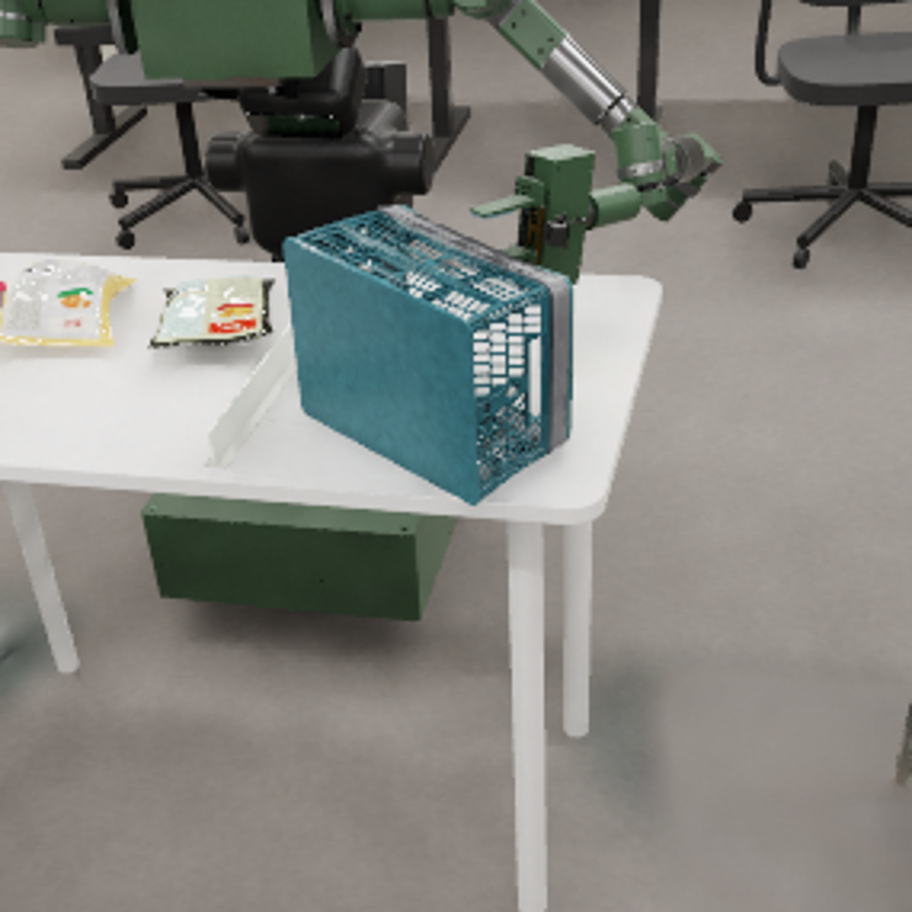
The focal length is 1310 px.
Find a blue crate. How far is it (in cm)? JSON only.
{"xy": [379, 347], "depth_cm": 138.8}
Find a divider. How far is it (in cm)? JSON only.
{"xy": [222, 440], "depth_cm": 148.4}
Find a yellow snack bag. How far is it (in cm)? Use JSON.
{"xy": [59, 289], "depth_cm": 177.9}
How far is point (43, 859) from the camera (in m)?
2.052
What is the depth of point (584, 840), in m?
2.001
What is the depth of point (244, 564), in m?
2.377
